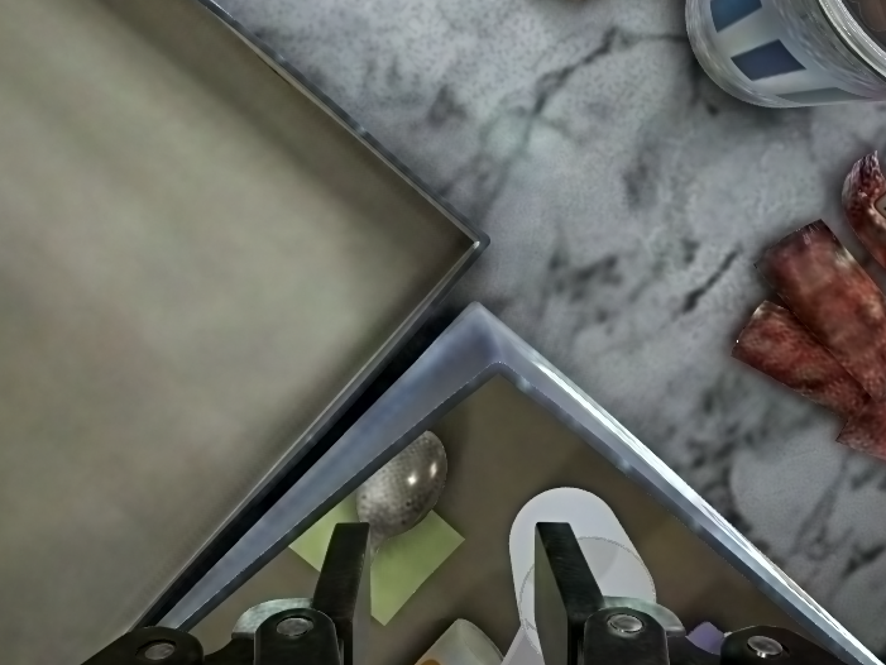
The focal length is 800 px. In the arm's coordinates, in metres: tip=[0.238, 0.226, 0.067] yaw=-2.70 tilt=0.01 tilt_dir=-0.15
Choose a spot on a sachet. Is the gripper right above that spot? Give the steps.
Sachet: pixel (798, 258)
Spot straight below the gripper: (444, 392)
Offset right in the picture ≈ 0.131 m
Offset up in the picture ≈ 0.052 m
Picture right, in the arm's axes = (cos(yaw), sin(yaw)) = (cos(-2.70), sin(-2.70)) = (-0.904, -0.427)
Picture up, in the arm's axes = (-sin(yaw), cos(yaw)) = (0.427, -0.904)
Move = offset right · picture right + offset up · picture up = 0.131 · (-0.904, -0.427) + 0.052 · (0.427, -0.904) = (-0.096, -0.103) m
Target = tip + move = (0.238, 0.226) + (-0.096, -0.103) = (0.142, 0.123) m
Distance to move = √((-0.096)² + (-0.103)²) = 0.141 m
Lined up (within 0.02 m)? 0.141 ≥ 0.02, so no
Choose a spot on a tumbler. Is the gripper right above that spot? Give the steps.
Tumbler: pixel (745, 5)
Spot straight below the gripper: (444, 392)
Offset right in the picture ≈ 0.084 m
Offset up in the picture ≈ 0.129 m
Picture right, in the arm's axes = (cos(yaw), sin(yaw)) = (cos(-2.70), sin(-2.70)) = (-0.904, -0.427)
Picture up, in the arm's axes = (-sin(yaw), cos(yaw)) = (0.427, -0.904)
Move = offset right · picture right + offset up · picture up = 0.084 · (-0.904, -0.427) + 0.129 · (0.427, -0.904) = (-0.021, -0.152) m
Target = tip + move = (0.238, 0.226) + (-0.021, -0.152) = (0.217, 0.074) m
Distance to move = √((-0.021)² + (-0.152)²) = 0.153 m
Lined up (within 0.02 m)? 0.153 ≥ 0.02, so no
